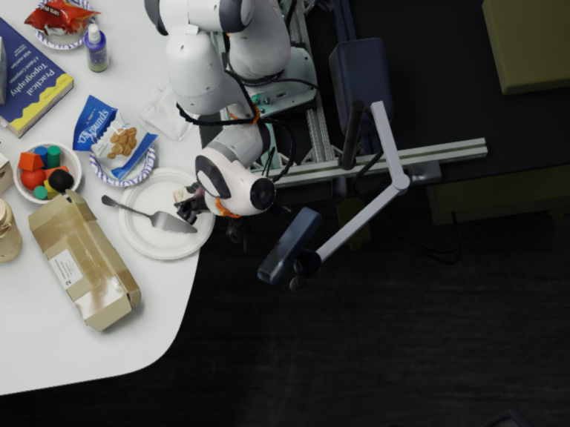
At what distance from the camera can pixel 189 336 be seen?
13.512ft

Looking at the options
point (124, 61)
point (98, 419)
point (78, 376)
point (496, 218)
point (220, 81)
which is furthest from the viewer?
point (496, 218)

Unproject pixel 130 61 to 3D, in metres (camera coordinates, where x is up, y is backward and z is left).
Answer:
(0.366, -3.539, 0.371)

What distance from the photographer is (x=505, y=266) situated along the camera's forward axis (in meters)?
4.246

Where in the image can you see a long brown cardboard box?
(80, 246)

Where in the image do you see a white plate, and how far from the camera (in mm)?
[148,236], 3393 mm

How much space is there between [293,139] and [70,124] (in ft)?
2.022

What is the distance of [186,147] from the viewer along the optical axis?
3475mm

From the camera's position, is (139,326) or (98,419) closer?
(139,326)

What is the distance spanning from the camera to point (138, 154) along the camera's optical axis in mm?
3424

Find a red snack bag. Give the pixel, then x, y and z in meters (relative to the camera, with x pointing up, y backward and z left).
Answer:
(47, 21), at (0.456, -3.491, 0.563)

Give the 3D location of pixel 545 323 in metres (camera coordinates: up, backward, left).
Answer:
(-0.315, -4.196, -0.743)

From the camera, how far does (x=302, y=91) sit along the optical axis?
3456 mm

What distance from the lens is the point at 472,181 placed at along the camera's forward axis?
410.8 centimetres

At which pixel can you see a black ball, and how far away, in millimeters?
(58, 178), 3334 millimeters

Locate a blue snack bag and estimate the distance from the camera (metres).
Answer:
[116,155], 3.400 metres

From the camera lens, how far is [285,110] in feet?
11.348

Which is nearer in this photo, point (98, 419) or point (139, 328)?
point (139, 328)

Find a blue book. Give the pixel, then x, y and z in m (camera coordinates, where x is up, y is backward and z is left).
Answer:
(24, 100), at (0.265, -3.440, 0.611)

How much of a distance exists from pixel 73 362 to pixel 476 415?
1.311m

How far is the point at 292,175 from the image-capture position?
135.17 inches

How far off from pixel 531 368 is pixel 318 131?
111.0 cm

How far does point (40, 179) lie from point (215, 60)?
708 millimetres
